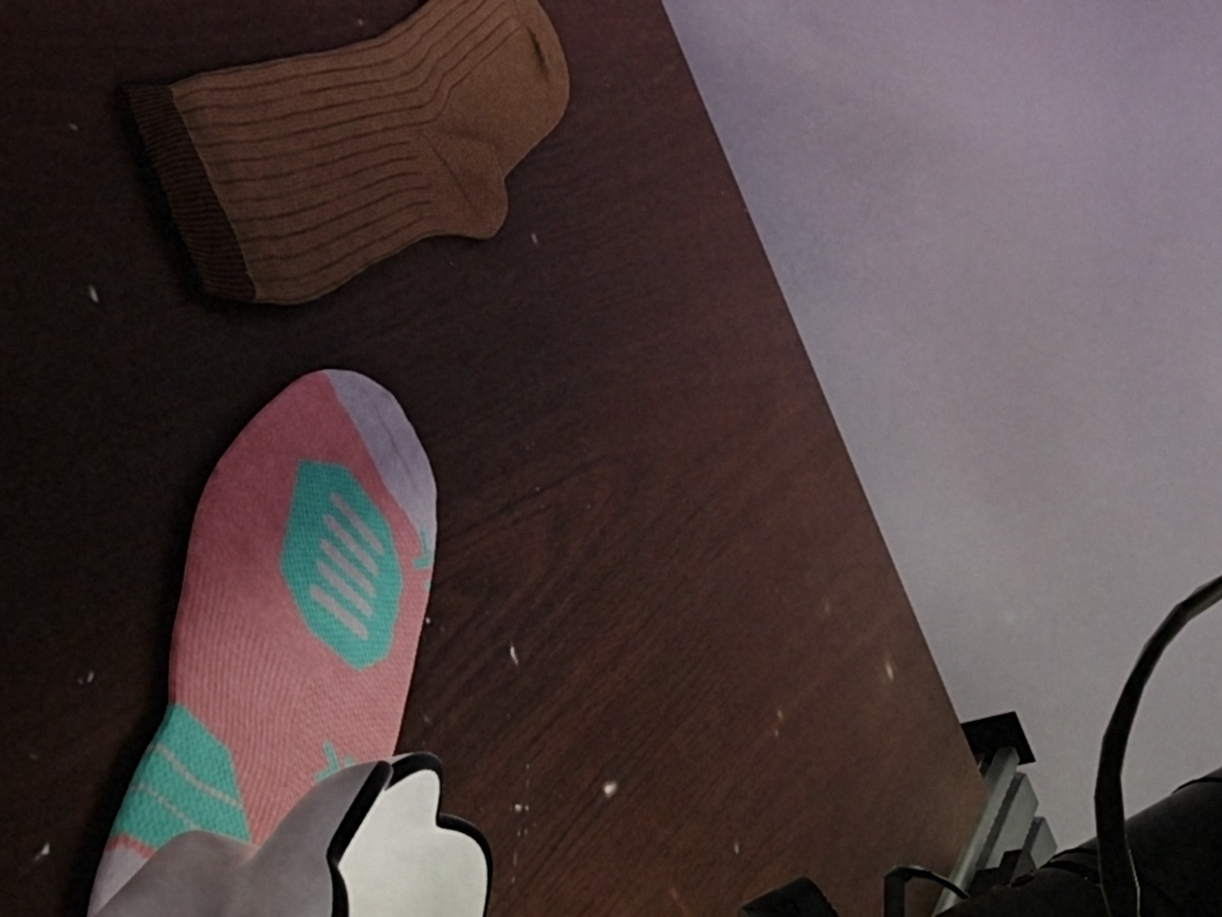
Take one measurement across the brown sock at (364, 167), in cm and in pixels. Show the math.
Real size: about 8.1 cm
Endpoints: (333, 49), (388, 255)
Size in the image = sqrt((388 - 333)^2 + (255 - 49)^2) = 213 px
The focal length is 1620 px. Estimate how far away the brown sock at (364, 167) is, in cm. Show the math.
Depth = focal length * real size / size in the image = 1620 * 8.1 / 213 = 61.6 cm
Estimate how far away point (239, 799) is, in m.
0.441
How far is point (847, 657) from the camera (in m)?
0.827
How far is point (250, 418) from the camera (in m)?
0.505
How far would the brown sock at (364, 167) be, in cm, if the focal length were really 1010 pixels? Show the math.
Depth = focal length * real size / size in the image = 1010 * 8.1 / 213 = 38.4 cm
